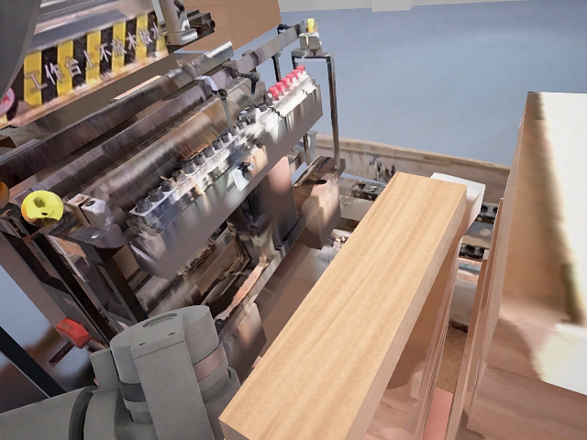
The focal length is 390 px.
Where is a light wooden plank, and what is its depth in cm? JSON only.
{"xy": [315, 401], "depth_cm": 13.8}
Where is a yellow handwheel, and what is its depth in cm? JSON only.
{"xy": [49, 212], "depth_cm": 54.8}
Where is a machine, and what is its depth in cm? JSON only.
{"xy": [121, 109], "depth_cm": 78.6}
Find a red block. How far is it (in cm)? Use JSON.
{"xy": [71, 326], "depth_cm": 79.7}
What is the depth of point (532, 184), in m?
0.172
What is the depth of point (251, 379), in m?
0.148
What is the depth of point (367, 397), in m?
0.140
